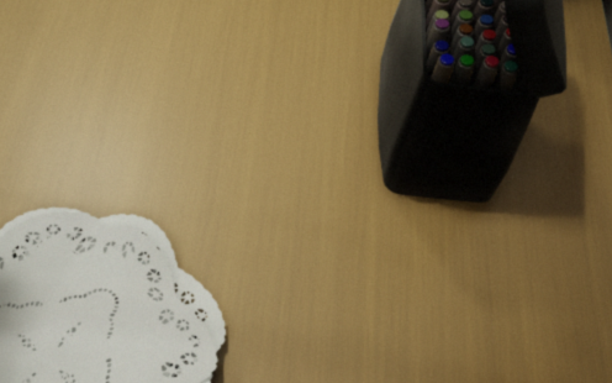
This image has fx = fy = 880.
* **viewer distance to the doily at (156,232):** 75.9 centimeters
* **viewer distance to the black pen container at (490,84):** 71.7 centimeters
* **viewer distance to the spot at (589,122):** 90.4 centimeters
